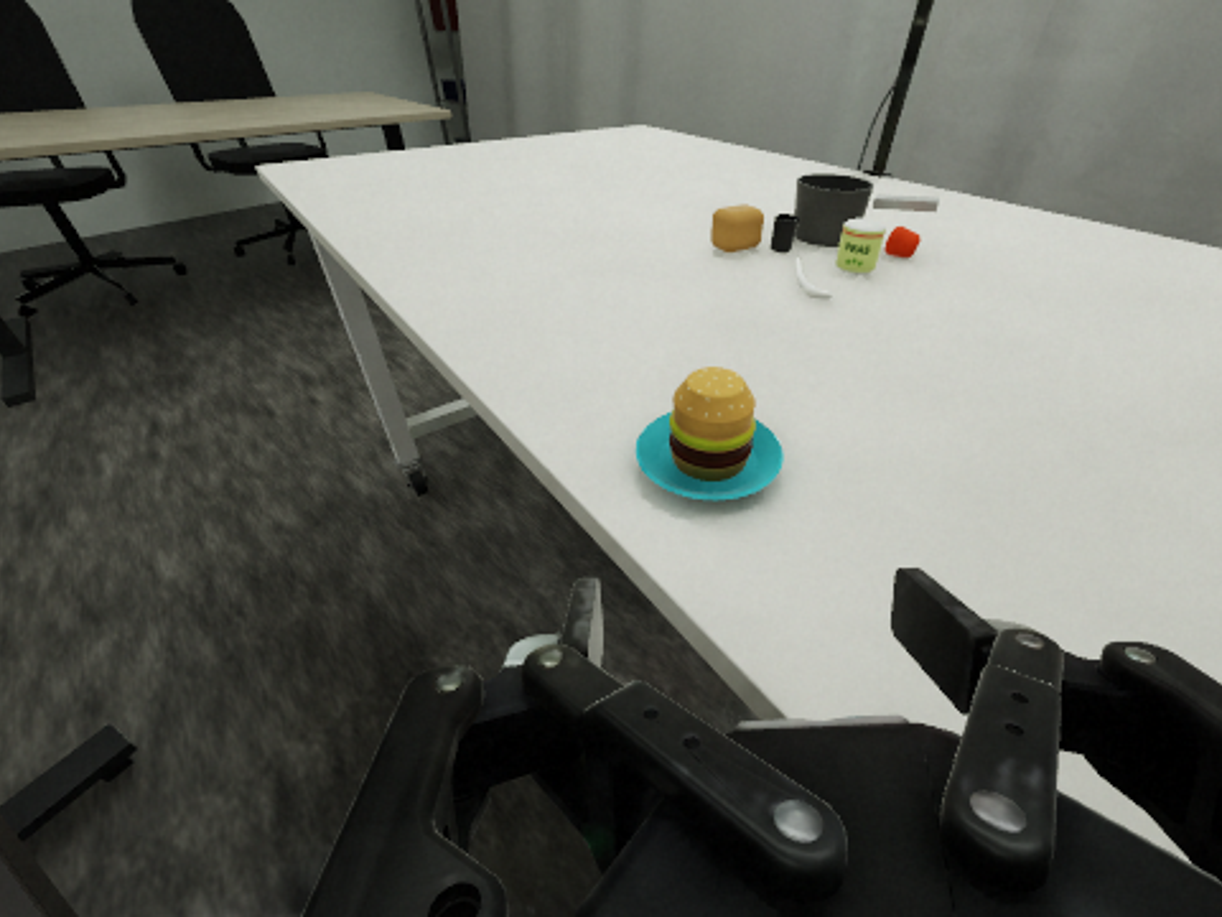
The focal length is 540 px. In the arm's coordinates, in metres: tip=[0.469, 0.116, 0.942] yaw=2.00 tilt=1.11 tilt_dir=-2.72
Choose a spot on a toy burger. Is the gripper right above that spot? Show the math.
Toy burger: at (703, 406)
Spot straight below the gripper: below the image
Offset right in the image ≈ 0.007 m
Offset up in the image ≈ 0.148 m
Image right, in the arm's axes = (cos(yaw), sin(yaw)) = (cos(2.00), sin(2.00)) = (-0.416, 0.909)
Image up, in the arm's axes = (-sin(yaw), cos(yaw)) = (-0.909, -0.416)
Move = offset right × image right + offset up × image up = 0.007 × (-0.416, 0.909) + 0.148 × (-0.909, -0.416) = (-0.137, -0.055) m
Target = tip + move = (0.469, 0.116) + (-0.137, -0.055) = (0.332, 0.061) m
Distance to move = √((-0.137)² + (-0.055)²) = 0.148 m
Lined up (within 0.02 m)? 0.148 ≥ 0.02, so no
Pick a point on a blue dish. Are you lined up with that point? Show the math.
Blue dish: at (770, 454)
Spot straight below the gripper: below the image
Offset right in the image ≈ 0.056 m
Offset up in the image ≈ 0.163 m
Image right, in the arm's axes = (cos(yaw), sin(yaw)) = (cos(2.00), sin(2.00)) = (-0.416, 0.909)
Image up, in the arm's axes = (-sin(yaw), cos(yaw)) = (-0.909, -0.416)
Move = offset right × image right + offset up × image up = 0.056 × (-0.416, 0.909) + 0.163 × (-0.909, -0.416) = (-0.171, -0.017) m
Target = tip + move = (0.469, 0.116) + (-0.171, -0.017) = (0.298, 0.099) m
Distance to move = √((-0.171)² + (-0.017)²) = 0.172 m
Lined up (within 0.02 m)? 0.172 ≥ 0.02, so no
